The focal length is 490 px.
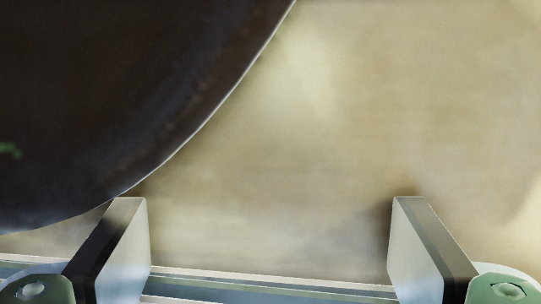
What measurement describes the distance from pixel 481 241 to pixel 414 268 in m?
0.034

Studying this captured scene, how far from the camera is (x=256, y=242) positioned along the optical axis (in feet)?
0.422

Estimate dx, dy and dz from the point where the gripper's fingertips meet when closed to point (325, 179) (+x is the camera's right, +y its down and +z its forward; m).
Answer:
(0.014, -0.012, -0.010)

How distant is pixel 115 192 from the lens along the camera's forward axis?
10.7 cm

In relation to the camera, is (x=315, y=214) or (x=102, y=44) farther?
(x=315, y=214)

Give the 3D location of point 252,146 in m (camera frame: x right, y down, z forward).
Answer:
(-0.004, -0.001, 0.117)

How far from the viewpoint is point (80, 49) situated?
0.089 m

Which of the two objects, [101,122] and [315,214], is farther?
[315,214]

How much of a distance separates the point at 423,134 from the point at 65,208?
0.083m

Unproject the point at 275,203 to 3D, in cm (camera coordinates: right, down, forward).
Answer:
(0.1, 1.3, 12.4)

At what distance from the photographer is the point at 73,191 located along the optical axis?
0.338 feet

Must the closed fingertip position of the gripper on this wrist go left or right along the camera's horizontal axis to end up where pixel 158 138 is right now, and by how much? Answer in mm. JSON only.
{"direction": "left", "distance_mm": 22}

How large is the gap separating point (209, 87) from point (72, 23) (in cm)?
2.6

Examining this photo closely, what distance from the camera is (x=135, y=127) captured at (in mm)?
96

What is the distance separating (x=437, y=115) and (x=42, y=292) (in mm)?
88

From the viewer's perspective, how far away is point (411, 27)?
0.106 metres

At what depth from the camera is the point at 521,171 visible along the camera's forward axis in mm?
120

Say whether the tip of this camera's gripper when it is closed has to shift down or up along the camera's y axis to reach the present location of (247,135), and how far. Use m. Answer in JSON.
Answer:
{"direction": "up", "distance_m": 0.022}

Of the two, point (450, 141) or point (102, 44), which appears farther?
point (450, 141)

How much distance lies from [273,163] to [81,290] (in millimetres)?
52

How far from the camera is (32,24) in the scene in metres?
0.087

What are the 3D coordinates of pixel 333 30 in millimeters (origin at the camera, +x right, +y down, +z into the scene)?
(14, -26, 106)

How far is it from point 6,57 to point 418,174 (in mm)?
92

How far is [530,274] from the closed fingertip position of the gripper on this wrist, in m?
0.071

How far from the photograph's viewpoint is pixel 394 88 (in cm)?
11.1
